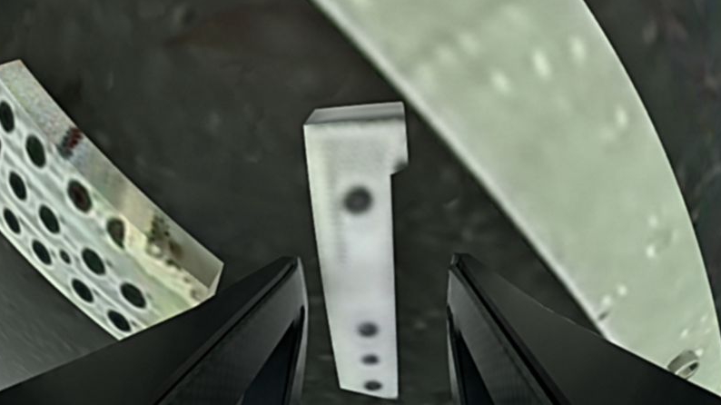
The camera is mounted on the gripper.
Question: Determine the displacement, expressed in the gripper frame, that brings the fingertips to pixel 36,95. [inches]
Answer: left 3.8 in, up 1.9 in, forward 0.4 in

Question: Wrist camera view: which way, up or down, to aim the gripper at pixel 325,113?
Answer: up

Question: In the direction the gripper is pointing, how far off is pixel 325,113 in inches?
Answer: 0.4 in

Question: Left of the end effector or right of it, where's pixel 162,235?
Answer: left

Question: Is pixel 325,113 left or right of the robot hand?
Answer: left

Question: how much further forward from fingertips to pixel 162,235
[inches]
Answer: 0.3 in

